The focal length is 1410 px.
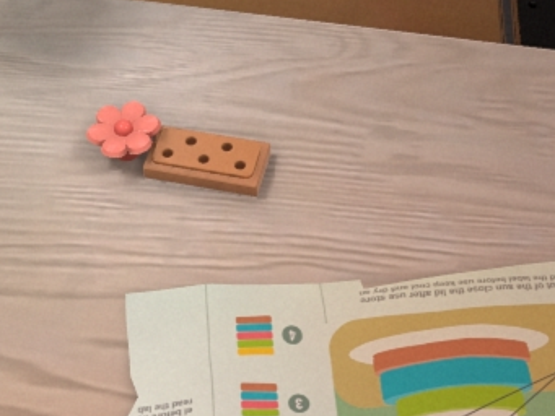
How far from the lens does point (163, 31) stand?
33.03 inches

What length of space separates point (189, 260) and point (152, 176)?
59 mm

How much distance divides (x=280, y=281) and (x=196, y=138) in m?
0.10

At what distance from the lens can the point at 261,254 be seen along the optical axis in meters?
0.74

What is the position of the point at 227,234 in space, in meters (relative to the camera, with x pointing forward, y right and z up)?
(0.744, -0.027, -0.014)

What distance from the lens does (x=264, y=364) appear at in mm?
688

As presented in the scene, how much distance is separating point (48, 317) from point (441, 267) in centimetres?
20.2

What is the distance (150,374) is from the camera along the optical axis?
2.256 feet

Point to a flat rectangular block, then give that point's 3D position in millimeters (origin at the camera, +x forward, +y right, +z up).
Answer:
(218, 158), at (759, -32, 27)

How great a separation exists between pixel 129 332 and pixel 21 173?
12.7 cm

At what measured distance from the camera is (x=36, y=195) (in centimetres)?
76.4

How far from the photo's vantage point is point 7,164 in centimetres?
77.9

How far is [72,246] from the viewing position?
29.23 inches

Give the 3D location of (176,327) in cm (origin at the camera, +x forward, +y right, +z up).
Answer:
(70.3, -5.0, -6.0)

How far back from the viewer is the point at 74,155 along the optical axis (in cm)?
78.1
